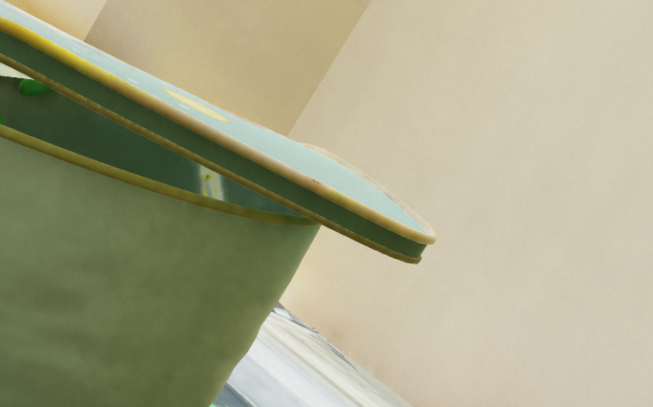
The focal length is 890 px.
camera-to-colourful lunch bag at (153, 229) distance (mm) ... 286
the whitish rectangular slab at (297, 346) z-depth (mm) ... 582
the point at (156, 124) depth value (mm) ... 267
